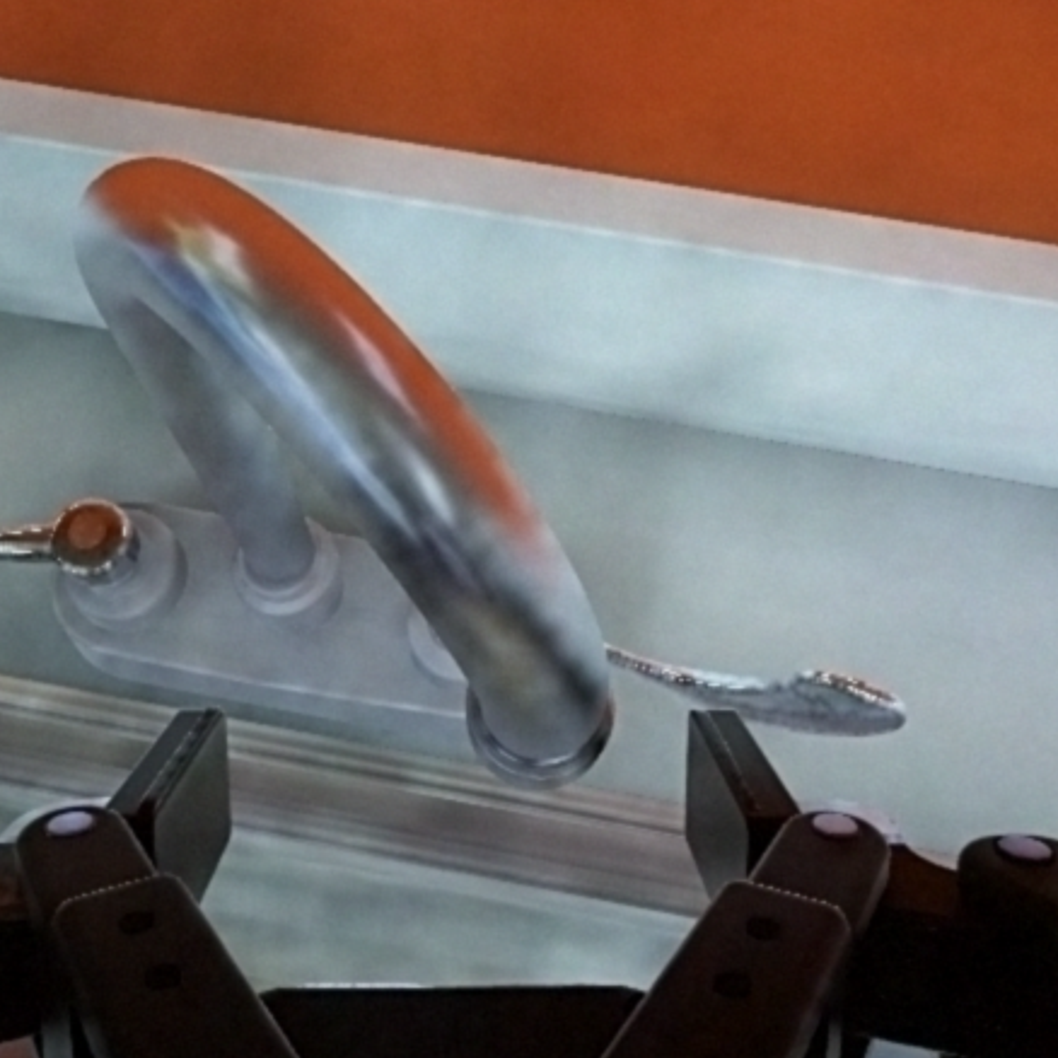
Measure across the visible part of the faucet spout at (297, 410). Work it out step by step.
Actual span ≈ 9.8 cm
Endpoints: (106, 171), (586, 771)
Span in pixels = √((586 − 106)² + (771 − 171)²) = 768 px
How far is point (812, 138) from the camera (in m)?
0.263
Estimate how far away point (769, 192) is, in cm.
28.3
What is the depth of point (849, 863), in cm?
11.5
